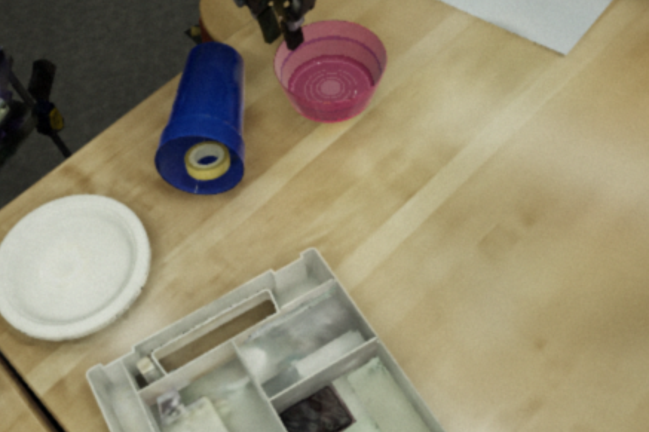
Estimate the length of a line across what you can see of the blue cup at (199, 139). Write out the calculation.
Physical size ≈ 16.1 cm
Edge pixels: (199, 44), (199, 194)
Apparent size = 194 - 44 = 150 px
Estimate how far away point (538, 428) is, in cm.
56.5
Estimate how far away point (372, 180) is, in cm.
70.6
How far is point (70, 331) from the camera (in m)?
0.624
